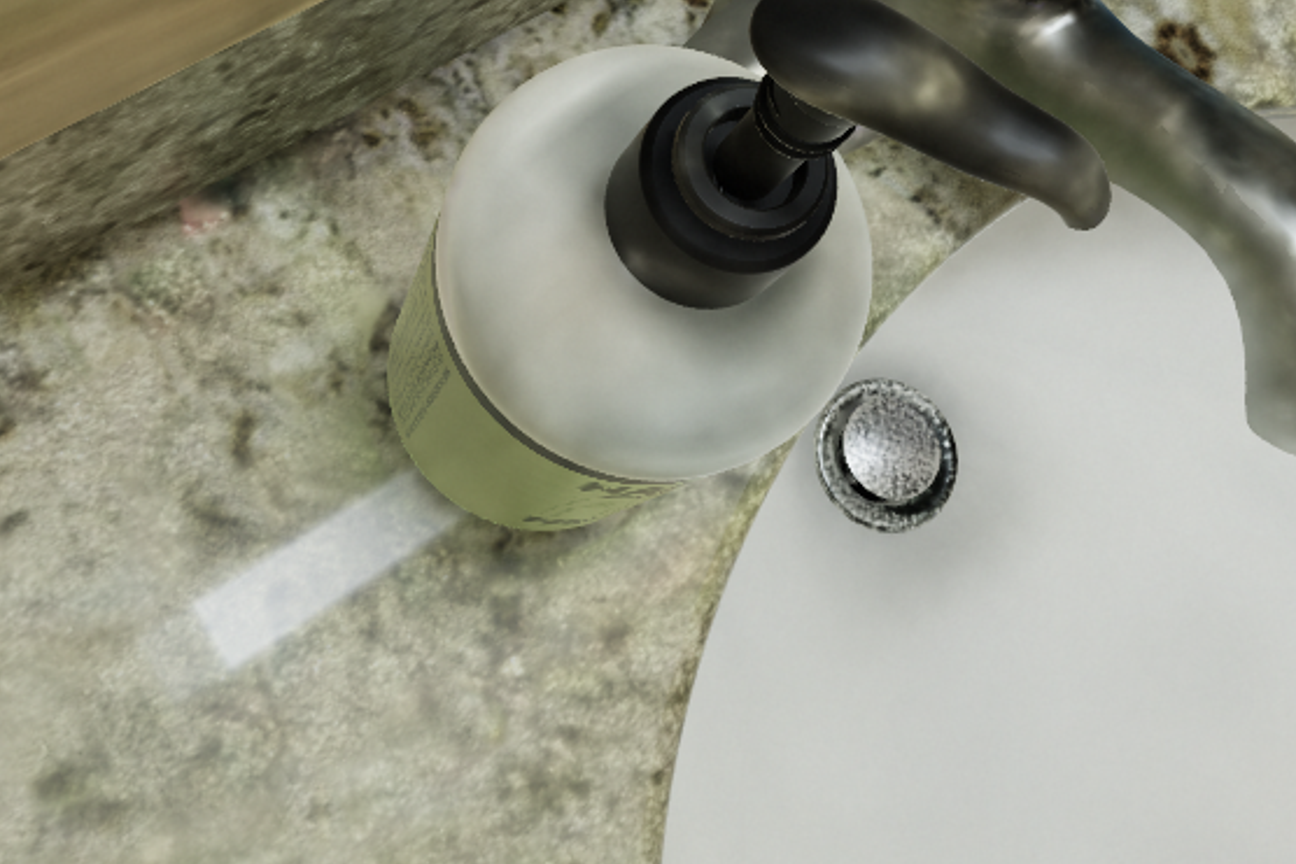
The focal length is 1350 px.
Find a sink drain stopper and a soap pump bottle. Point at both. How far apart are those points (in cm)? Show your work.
Sink drain stopper: pixel (884, 450), depth ≈ 48.2 cm
Soap pump bottle: pixel (604, 408), depth ≈ 18.5 cm
Gap across the image ≈ 11.6 cm
Depth gap = 48.2 − 18.5 = 29.7 cm
Total distance = √(gap across the image² + depth gap²) = √(11.6² + 29.7²) = 31.9 cm
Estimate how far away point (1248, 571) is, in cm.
49.7
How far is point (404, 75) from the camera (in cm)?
31.7
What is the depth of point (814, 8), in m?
0.135
